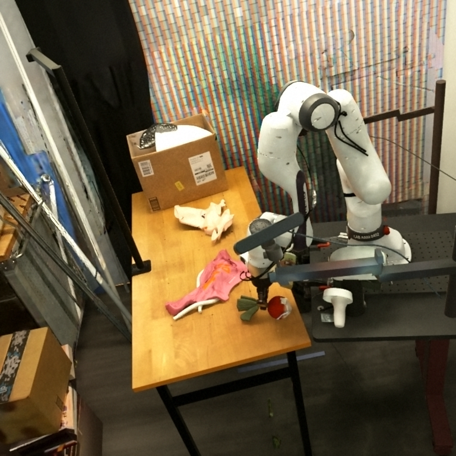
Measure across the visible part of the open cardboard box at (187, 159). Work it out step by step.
Physical size ≈ 39.1 cm
Opposite edges: (137, 175), (219, 150)
Size in the image = √((219 − 137)² + (175 − 150)²) = 86 px
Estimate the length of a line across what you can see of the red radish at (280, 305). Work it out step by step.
Physical size ≈ 7.8 cm
Opposite edges: (271, 315), (287, 299)
Size in the image = √((287 − 271)² + (315 − 299)²) = 23 px
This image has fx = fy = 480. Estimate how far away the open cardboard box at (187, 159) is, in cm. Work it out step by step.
Distance = focal length × physical size ÷ size in the image = 480 × 39.1 ÷ 86 = 218.2 cm
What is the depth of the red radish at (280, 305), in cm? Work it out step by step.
Distance = focal length × physical size ÷ size in the image = 480 × 7.8 ÷ 23 = 162.8 cm
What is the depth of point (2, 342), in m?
1.935
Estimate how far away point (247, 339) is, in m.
1.607
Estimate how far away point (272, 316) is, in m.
1.615
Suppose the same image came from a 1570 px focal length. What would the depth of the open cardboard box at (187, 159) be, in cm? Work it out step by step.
Distance = focal length × physical size ÷ size in the image = 1570 × 39.1 ÷ 86 = 713.8 cm
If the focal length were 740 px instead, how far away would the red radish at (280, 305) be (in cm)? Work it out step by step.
Distance = focal length × physical size ÷ size in the image = 740 × 7.8 ÷ 23 = 251.0 cm
